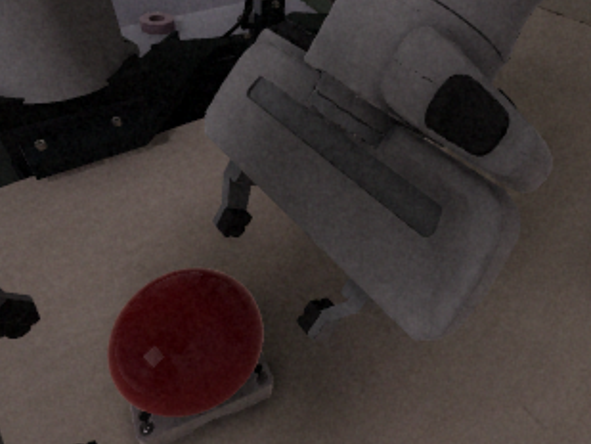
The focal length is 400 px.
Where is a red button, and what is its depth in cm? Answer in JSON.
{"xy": [182, 356], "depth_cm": 20.7}
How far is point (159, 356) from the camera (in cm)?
20.7
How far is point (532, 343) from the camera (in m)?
0.303
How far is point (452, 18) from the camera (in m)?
0.159
